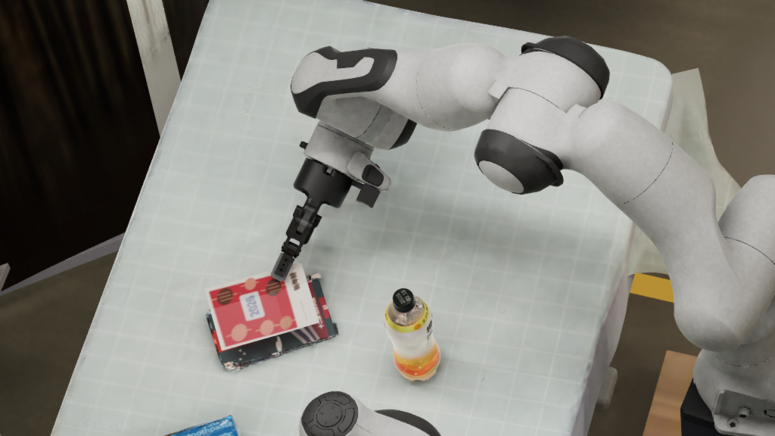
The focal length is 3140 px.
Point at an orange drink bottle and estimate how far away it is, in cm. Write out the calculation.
Location: (408, 353)
Endpoints: (392, 343), (432, 334)
Span in pixels = sqrt((432 - 392)^2 + (343 - 334)^2) = 41 px
Actual span: about 5.7 cm
Distance = focal length * actual span / span in pixels = 3140 * 5.7 / 41 = 436.5 cm
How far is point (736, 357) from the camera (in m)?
4.194
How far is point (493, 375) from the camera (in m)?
4.419
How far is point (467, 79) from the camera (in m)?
4.023
